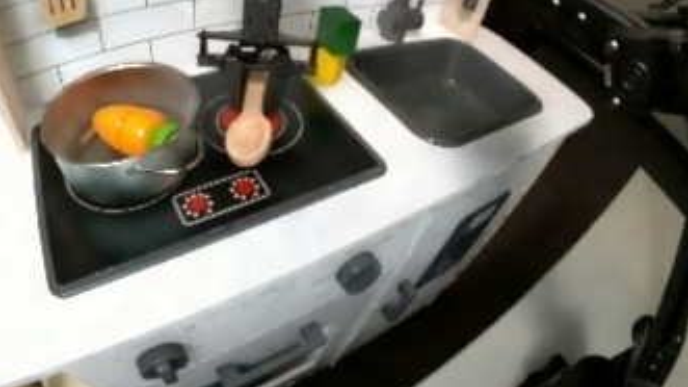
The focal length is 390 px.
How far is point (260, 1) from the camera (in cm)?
26.5
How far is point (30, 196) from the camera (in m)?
0.26
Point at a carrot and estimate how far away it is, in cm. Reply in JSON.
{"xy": [109, 130], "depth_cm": 27.2}
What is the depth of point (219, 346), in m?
0.32
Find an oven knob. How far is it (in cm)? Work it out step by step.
Pixel: (364, 275)
Endpoints: (343, 288), (376, 256)
Apparent size = sqrt((376 - 343)^2 + (288 - 256)^2) = 46 px
Real size ≈ 3.9 cm
Depth = focal length * real size / apparent size = 390 * 3.9 / 46 = 33.1 cm
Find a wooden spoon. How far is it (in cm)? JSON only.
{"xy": [246, 132], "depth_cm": 30.2}
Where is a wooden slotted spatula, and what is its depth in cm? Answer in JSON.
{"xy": [77, 13], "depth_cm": 27.8}
